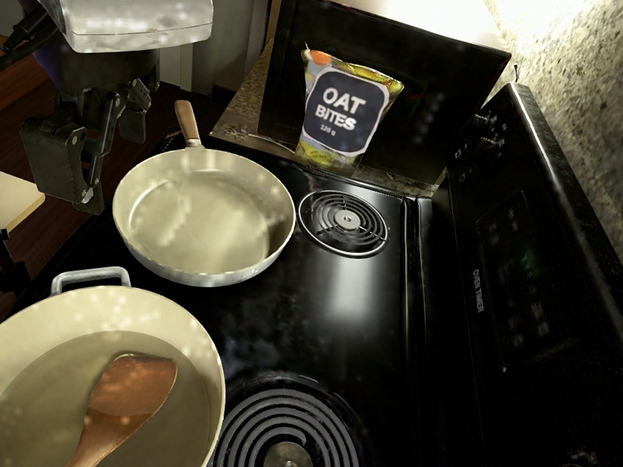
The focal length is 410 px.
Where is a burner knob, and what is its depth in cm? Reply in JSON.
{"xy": [483, 150], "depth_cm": 63.2}
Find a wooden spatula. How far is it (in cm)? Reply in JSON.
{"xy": [113, 428], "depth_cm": 42.8}
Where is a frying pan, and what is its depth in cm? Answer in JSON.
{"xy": [198, 189], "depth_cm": 75.5}
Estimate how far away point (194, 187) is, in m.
0.758
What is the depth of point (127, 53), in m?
0.235
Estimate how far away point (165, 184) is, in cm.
74.3
